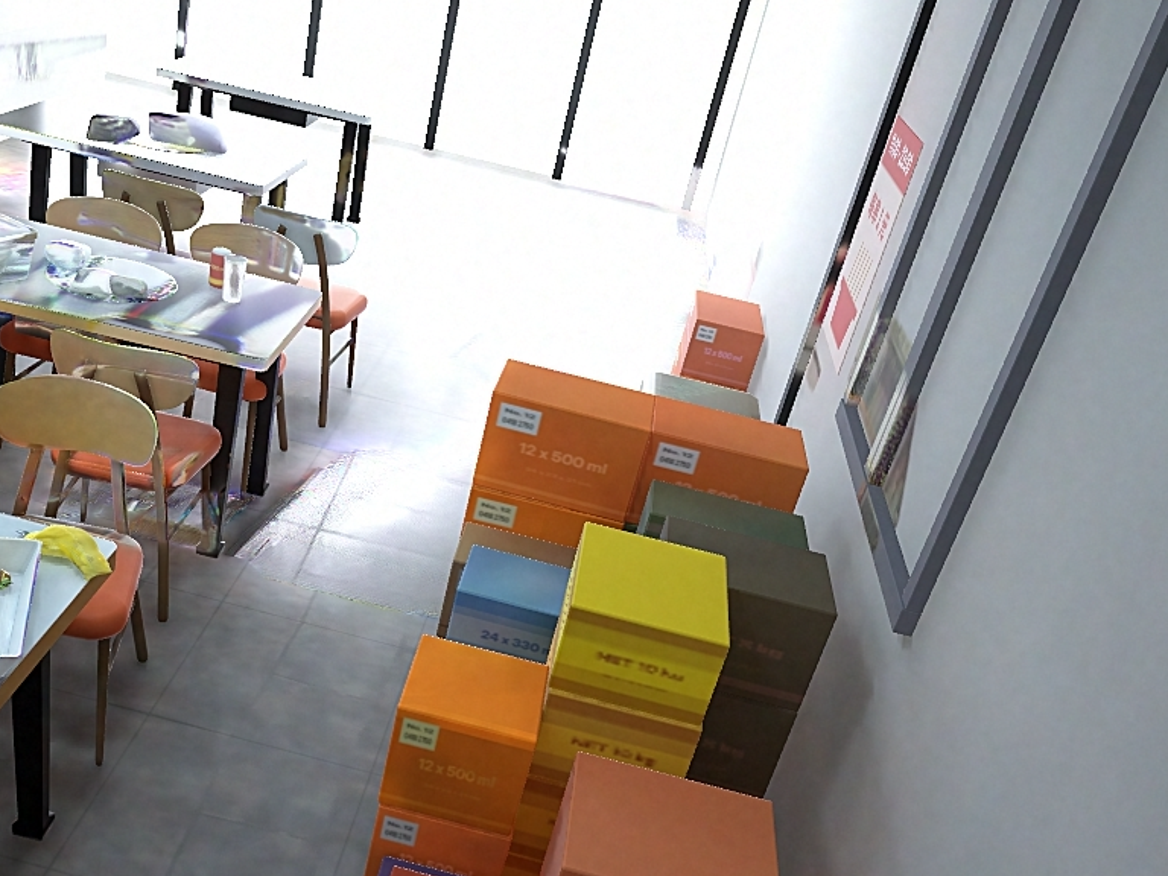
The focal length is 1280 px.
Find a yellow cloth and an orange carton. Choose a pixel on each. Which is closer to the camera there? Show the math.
Yellow cloth: pixel (72, 543), depth ≈ 251.0 cm
Orange carton: pixel (461, 747), depth ≈ 210.8 cm
Compare the depths: 210.8 < 251.0
Closer to the camera: orange carton
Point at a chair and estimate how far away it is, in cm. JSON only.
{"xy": [101, 414], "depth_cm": 312.0}
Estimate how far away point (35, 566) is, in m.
2.376
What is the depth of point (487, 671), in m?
2.226
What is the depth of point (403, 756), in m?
2.137
